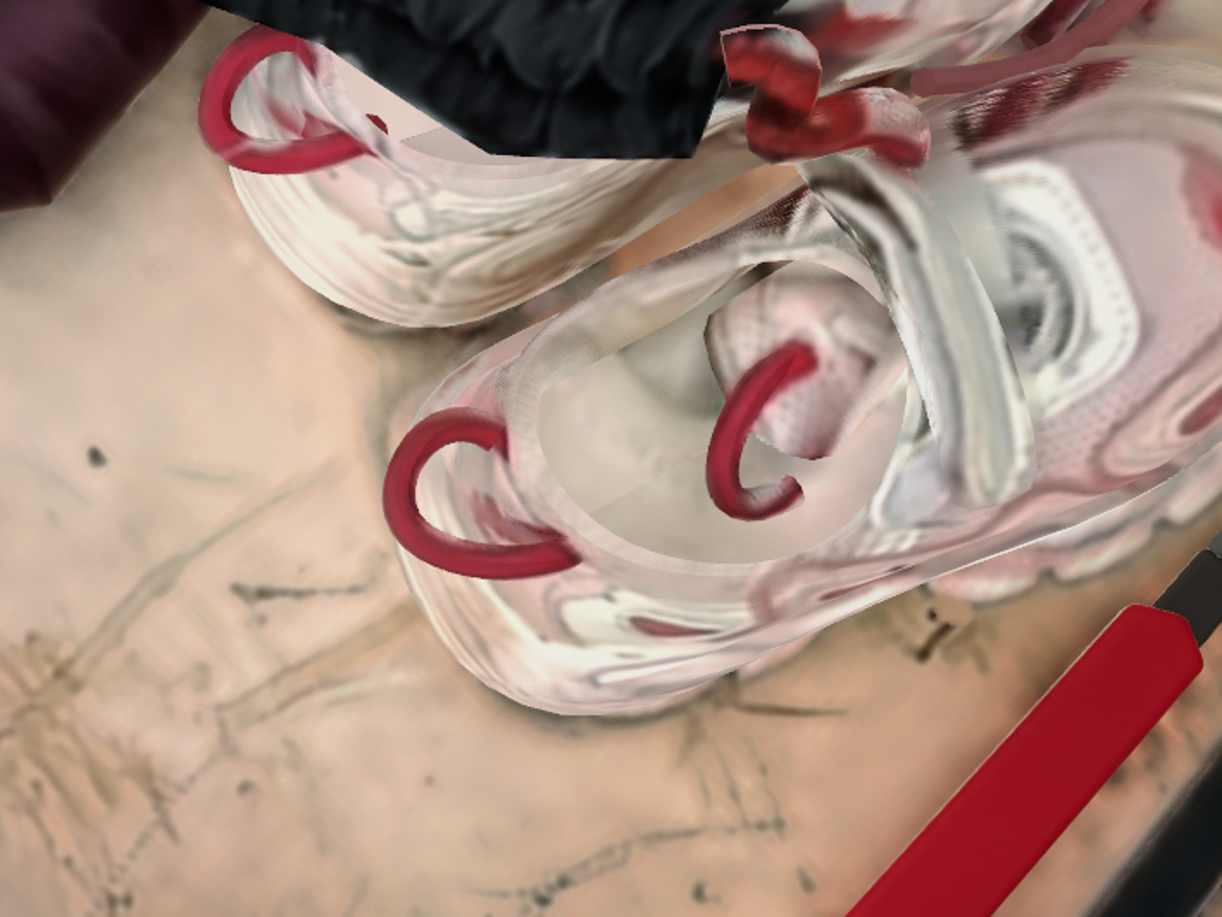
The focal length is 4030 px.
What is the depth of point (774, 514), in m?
0.609
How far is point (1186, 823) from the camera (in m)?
0.647
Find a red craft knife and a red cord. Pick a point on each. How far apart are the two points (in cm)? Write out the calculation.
Red craft knife: at (1107, 711), depth ≈ 64.2 cm
Red cord: at (1066, 45), depth ≈ 65.9 cm
Difference in the image plane ≈ 10.7 cm
Depth difference = 65.9 - 64.2 = 1.7 cm
Distance = sqrt(difference in the image plane^2 + depth difference^2) = sqrt(10.7^2 + 1.7^2) = 10.8 cm
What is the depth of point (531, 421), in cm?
60.4
